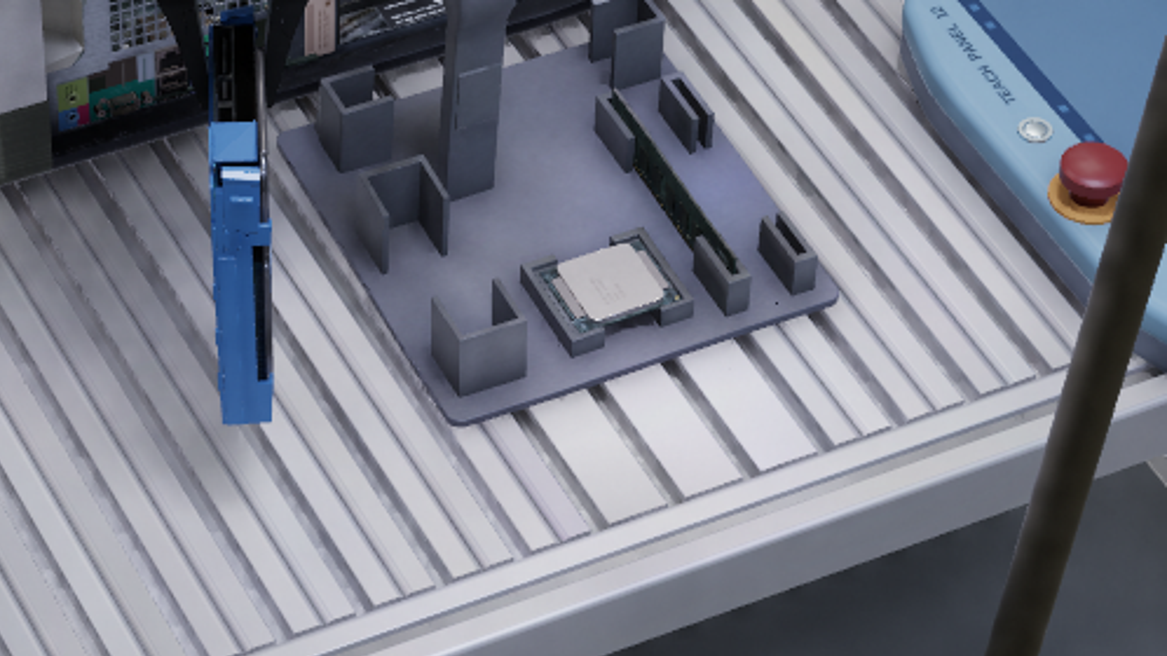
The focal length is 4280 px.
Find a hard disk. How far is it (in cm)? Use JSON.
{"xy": [240, 378], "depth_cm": 190.6}
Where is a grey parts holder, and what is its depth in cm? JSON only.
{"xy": [415, 190], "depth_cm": 208.9}
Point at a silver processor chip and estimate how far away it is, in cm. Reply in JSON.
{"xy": [577, 282], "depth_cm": 205.7}
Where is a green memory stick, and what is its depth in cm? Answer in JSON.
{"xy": [654, 165], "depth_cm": 210.3}
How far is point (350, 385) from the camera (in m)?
2.035
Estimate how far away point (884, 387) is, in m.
2.040
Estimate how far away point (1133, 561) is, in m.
2.659
